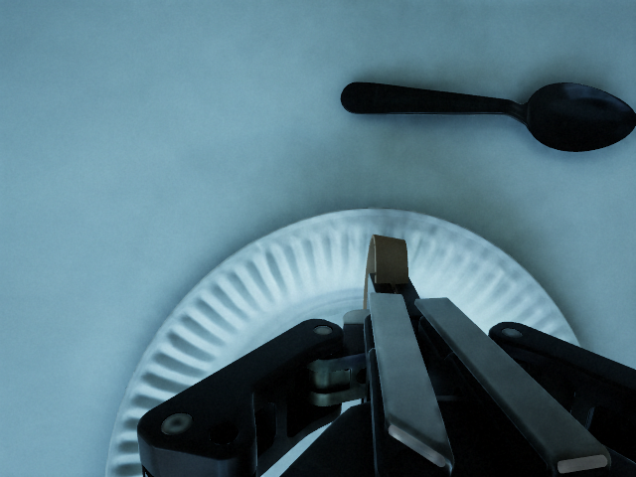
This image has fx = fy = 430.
Depth ordering question: the black spoon at pixel (563, 104) in front of the spot at pixel (323, 397) relative to the camera?
Answer: No
Depth ordering question: the rubber band at pixel (393, 260) in front of the spot at pixel (326, 154) relative to the camera?
Answer: Yes
Depth ordering question: the spot at pixel (391, 308) in front of the spot at pixel (418, 119) relative to the camera?
Answer: Yes
